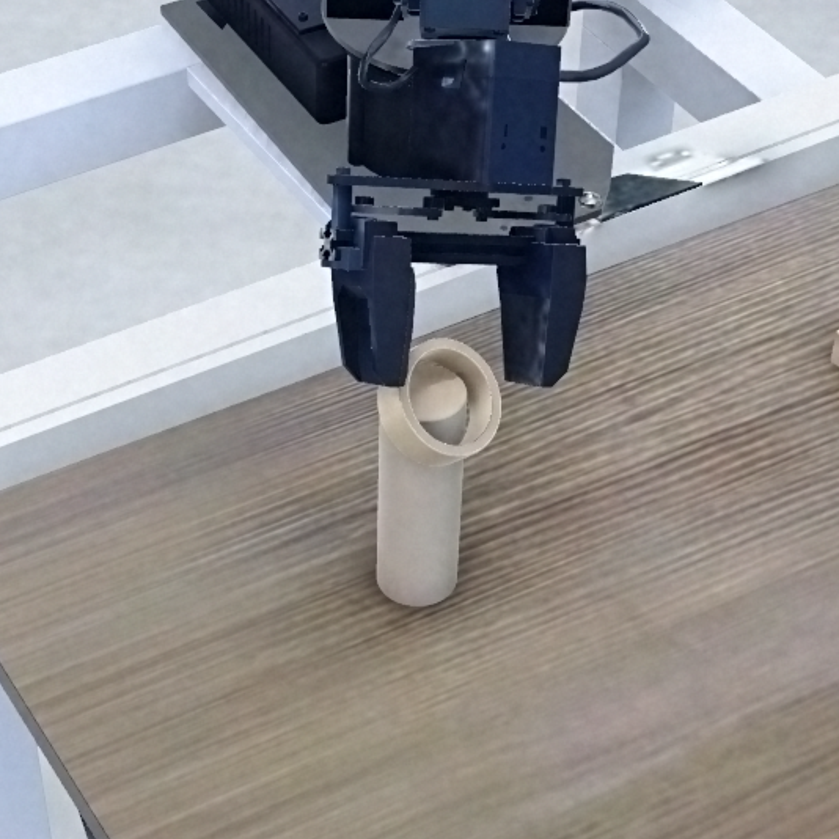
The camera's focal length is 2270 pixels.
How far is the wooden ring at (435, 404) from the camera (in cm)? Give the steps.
Actual size ≈ 4.3 cm
Edge pixels: (385, 430), (494, 375)
Apparent size = √((494 - 385)² + (430 - 375)²) = 122 px
Depth = focal length × actual size / apparent size = 2270 × 4.3 / 122 = 80.0 cm
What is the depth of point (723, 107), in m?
1.160
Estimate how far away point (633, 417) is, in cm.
89.8
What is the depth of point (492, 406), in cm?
76.8
